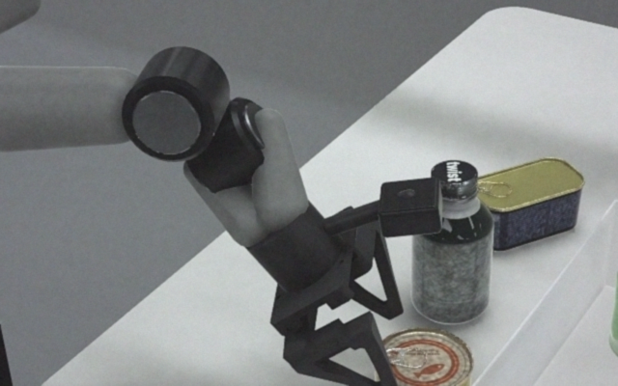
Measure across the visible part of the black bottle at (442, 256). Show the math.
Physical span ≈ 6.5 cm
Opposite edges: (411, 256), (492, 258)
Apparent span = √((492 - 411)² + (258 - 256)²) = 81 px
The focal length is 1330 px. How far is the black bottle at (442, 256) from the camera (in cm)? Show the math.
Distance from the camera = focal length · physical span / apparent span = 1330 · 6.5 / 81 = 106.7 cm
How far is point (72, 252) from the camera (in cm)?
254.4
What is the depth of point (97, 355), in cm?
106.7
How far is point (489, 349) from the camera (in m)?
1.06
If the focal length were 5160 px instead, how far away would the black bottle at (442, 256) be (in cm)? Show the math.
Distance from the camera = focal length · physical span / apparent span = 5160 · 6.5 / 81 = 414.1 cm
